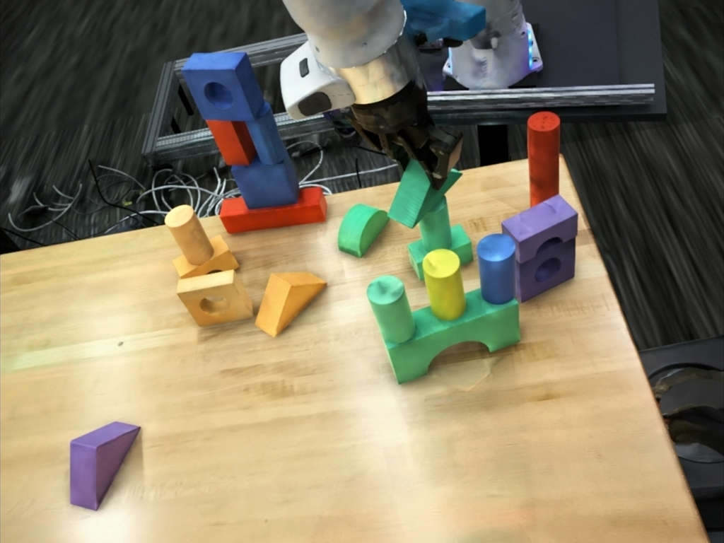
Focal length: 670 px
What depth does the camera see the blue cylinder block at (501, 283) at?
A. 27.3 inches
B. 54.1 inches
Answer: A. 27.3 inches
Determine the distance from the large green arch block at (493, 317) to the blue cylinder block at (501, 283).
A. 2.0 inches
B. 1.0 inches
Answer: A. 2.0 inches
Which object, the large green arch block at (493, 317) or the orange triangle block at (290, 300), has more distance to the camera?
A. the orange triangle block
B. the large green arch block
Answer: A. the orange triangle block
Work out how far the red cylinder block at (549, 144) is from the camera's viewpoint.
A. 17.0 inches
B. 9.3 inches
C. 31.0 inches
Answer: C. 31.0 inches
